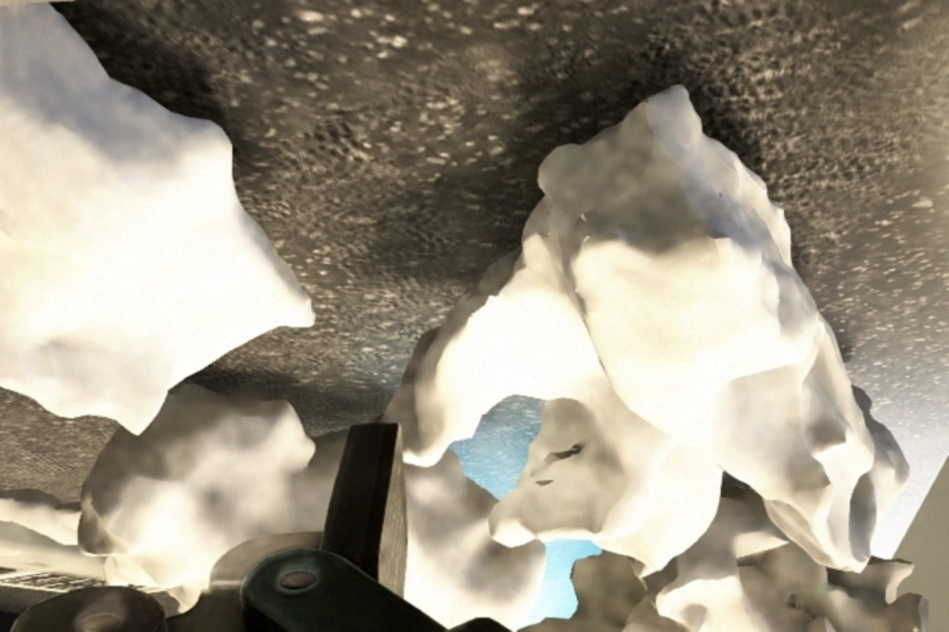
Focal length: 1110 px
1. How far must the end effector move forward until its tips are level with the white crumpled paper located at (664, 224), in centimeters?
~0.6 centimeters.
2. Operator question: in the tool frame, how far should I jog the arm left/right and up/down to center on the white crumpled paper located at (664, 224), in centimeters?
0.4 centimeters to the left; 3.2 centimeters up.
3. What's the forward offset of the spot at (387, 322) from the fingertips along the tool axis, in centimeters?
~12.1 centimeters.
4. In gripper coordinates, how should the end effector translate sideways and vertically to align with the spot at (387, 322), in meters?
0.052 meters to the left; 0.022 meters down.
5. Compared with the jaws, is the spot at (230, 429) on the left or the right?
Left.
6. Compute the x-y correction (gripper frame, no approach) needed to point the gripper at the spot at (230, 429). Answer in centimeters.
9.7 centimeters to the left; 5.7 centimeters down.
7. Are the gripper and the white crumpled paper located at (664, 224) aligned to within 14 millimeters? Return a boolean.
False
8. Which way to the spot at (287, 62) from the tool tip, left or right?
Left.
